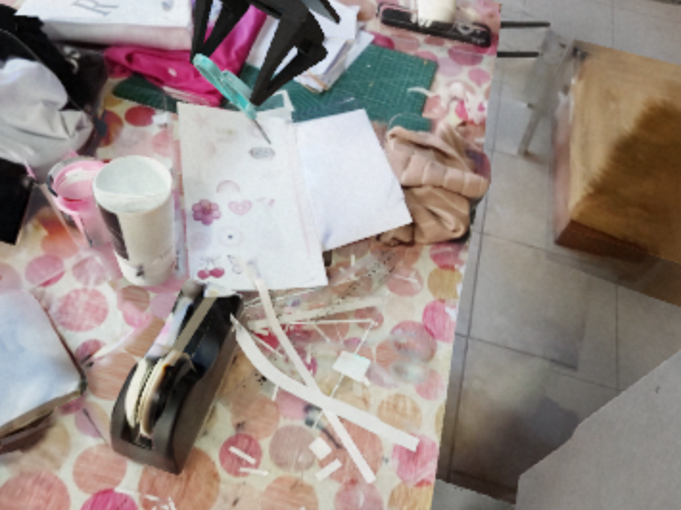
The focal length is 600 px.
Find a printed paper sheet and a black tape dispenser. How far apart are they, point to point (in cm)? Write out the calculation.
Printed paper sheet: pixel (210, 148), depth ~ 84.1 cm
Black tape dispenser: pixel (173, 380), depth ~ 56.9 cm
Gap in the image plane ~ 28.6 cm
Depth gap = 84.1 - 56.9 = 27.2 cm
Total distance = sqrt(gap in the image plane**2 + depth gap**2) = sqrt(28.6**2 + 27.2**2) = 39.5 cm
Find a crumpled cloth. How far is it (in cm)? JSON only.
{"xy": [35, 125], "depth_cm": 80.2}
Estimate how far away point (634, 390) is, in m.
0.46
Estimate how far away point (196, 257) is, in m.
0.76
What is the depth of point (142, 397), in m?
0.56
